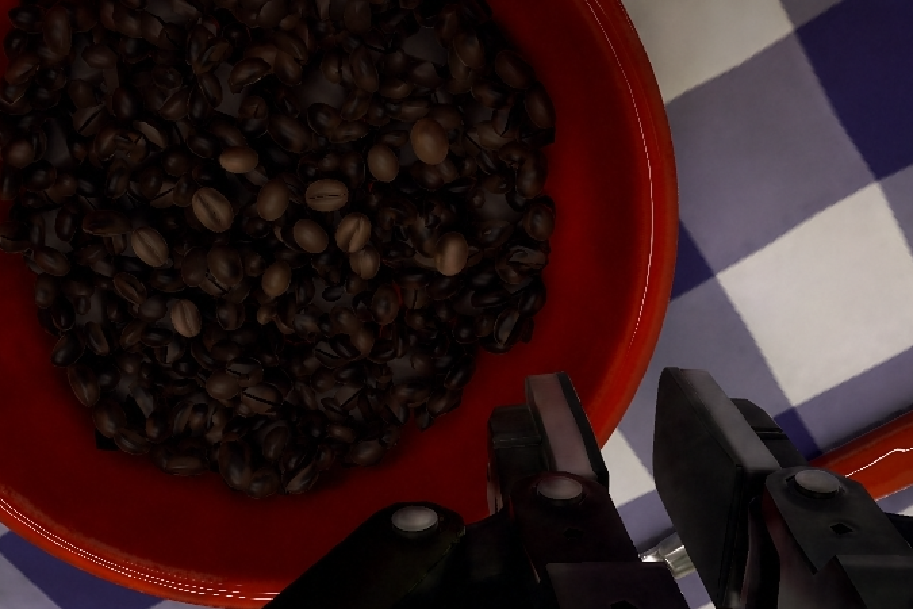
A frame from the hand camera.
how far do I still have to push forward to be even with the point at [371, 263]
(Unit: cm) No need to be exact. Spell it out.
seven centimetres
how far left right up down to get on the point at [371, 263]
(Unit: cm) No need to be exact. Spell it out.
left: four centimetres; up: one centimetre
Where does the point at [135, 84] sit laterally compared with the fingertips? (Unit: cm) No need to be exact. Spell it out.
left: nine centimetres
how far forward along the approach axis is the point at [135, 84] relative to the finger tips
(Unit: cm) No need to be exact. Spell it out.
seven centimetres
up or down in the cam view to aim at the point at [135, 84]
up
